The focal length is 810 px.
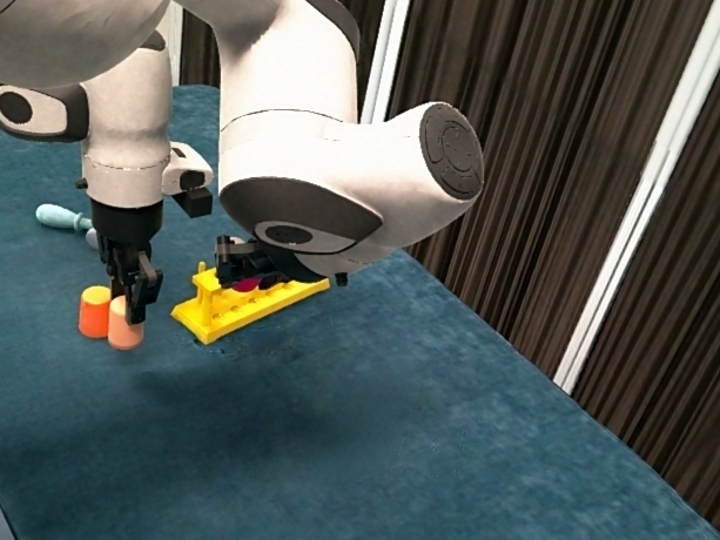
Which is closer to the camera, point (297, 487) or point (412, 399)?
point (297, 487)

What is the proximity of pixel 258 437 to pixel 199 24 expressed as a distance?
108.3 cm

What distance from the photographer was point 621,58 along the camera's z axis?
112.1cm

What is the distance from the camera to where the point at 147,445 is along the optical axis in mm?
938

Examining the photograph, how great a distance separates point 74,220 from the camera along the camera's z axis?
123.6cm

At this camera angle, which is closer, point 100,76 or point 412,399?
point 100,76

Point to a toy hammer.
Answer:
[55,213]

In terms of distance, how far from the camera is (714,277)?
1.022 metres

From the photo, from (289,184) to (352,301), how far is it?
0.721 metres

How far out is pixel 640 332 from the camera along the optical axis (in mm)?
1173

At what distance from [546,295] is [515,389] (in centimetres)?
26.4

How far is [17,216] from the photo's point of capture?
1.261m

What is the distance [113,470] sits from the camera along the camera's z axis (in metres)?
0.901

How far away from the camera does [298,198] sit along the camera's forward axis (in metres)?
0.520

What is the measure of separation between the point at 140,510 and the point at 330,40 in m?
0.558

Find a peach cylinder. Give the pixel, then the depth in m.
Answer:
(127, 336), 0.975 m

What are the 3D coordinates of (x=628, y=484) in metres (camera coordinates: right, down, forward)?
(0.343, 0.274, 1.011)

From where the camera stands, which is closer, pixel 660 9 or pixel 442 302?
pixel 660 9

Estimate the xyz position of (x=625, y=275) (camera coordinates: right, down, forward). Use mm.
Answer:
(403, 8, 1211)
